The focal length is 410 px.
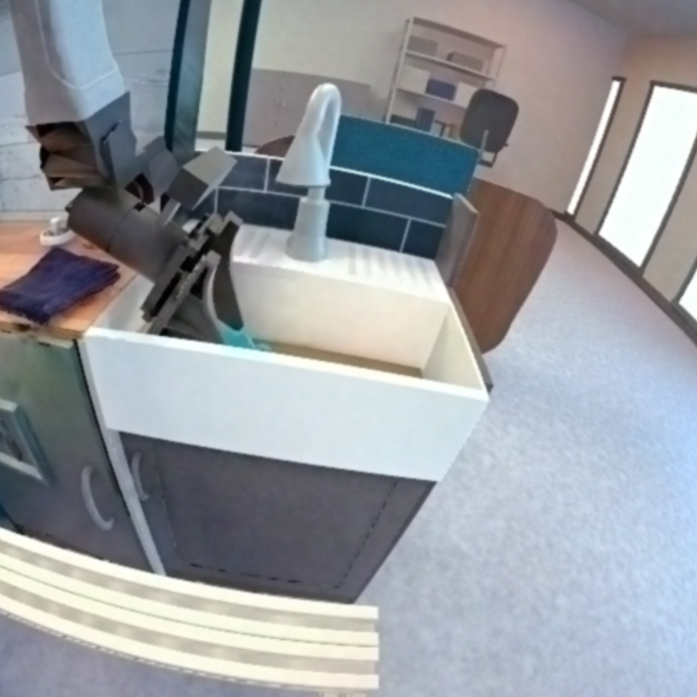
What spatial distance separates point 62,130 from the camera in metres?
0.229

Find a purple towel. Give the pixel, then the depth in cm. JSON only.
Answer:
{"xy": [57, 285], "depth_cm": 31.5}

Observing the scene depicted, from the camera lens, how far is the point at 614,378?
1.594 m

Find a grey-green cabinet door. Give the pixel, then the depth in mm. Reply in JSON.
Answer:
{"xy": [35, 477], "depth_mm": 400}

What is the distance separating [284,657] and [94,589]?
0.089 m

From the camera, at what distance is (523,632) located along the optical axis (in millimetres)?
631

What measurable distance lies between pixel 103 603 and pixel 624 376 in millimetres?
2058

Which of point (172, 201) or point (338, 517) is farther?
point (338, 517)

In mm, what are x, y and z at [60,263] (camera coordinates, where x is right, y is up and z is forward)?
(-288, 97, 342)

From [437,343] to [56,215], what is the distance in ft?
1.790

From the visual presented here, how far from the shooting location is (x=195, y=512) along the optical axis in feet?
1.515

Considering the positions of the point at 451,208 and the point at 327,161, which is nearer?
the point at 327,161

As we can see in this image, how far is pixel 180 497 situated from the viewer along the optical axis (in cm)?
44.3

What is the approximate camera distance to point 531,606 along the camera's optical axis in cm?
68.3

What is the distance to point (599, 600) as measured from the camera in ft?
2.321

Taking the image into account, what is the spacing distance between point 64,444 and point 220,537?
0.247 meters

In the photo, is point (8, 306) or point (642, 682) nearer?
point (8, 306)

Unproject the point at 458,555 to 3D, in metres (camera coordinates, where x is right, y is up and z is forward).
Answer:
(0.237, -0.424, 0.763)

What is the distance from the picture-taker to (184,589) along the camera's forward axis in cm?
14.6
